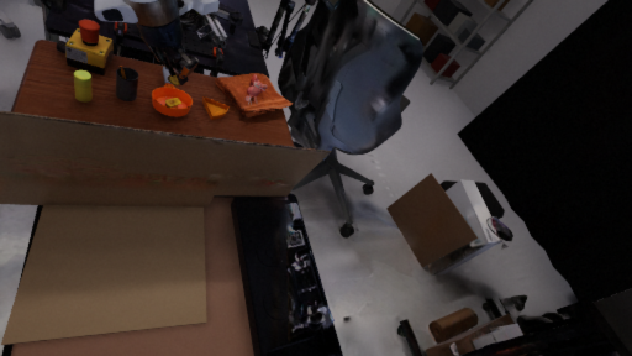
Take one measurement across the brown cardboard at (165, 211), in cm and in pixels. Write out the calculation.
Physical size: about 37.2 cm
Opposite edges: (165, 132), (165, 327)
Size in pixels = 327 - 132 = 195 px
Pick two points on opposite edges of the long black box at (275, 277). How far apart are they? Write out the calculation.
Physical size: about 18.1 cm
Opposite edges: (242, 283), (318, 270)
Size in pixels = sqrt((318 - 242)^2 + (283 - 270)^2) = 77 px
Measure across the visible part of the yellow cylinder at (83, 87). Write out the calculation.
Physical size: about 6.6 cm
Opposite edges: (82, 70), (84, 102)
Size in pixels = sqrt((84 - 82)^2 + (102 - 70)^2) = 32 px
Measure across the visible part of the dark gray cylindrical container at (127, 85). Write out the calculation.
Physical size: about 7.2 cm
Opposite edges: (127, 68), (127, 101)
Size in pixels = 101 - 68 = 33 px
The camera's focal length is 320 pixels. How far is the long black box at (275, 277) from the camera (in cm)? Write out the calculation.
Depth = focal length * physical size / size in pixels = 320 * 18.1 / 77 = 75.2 cm
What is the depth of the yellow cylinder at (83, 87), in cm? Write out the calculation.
Depth = focal length * physical size / size in pixels = 320 * 6.6 / 32 = 66.0 cm
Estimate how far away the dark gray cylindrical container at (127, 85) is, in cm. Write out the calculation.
Depth = focal length * physical size / size in pixels = 320 * 7.2 / 33 = 69.8 cm
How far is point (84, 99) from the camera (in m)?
0.688
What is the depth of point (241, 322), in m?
0.686
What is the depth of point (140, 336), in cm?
59.2
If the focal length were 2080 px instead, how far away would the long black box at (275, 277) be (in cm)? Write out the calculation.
Depth = focal length * physical size / size in pixels = 2080 * 18.1 / 77 = 488.9 cm
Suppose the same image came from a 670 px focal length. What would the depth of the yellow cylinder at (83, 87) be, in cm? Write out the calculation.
Depth = focal length * physical size / size in pixels = 670 * 6.6 / 32 = 138.2 cm
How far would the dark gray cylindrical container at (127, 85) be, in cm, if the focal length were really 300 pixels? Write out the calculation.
Depth = focal length * physical size / size in pixels = 300 * 7.2 / 33 = 65.5 cm
